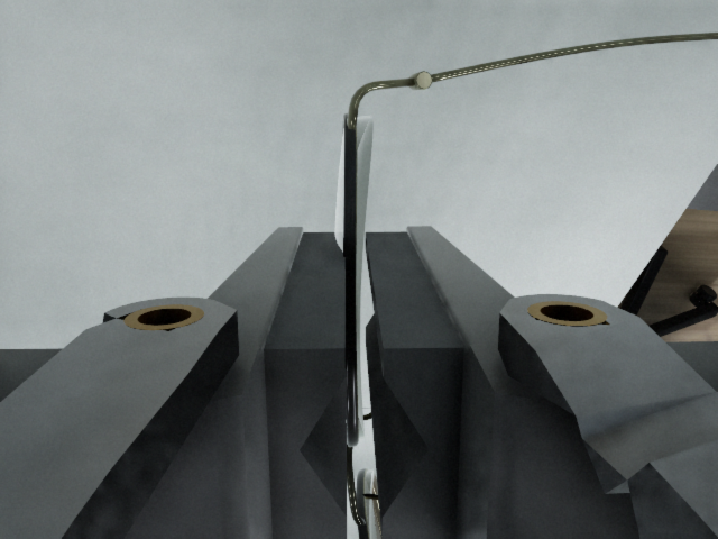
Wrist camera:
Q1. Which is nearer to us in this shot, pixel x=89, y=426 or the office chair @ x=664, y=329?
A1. pixel x=89, y=426

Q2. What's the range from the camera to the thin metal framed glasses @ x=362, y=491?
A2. about 13cm

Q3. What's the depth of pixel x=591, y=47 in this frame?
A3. about 10cm

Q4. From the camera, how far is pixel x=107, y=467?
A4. about 3cm

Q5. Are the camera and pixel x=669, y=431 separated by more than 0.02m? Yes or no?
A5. yes

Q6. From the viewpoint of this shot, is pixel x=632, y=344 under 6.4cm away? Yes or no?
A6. yes

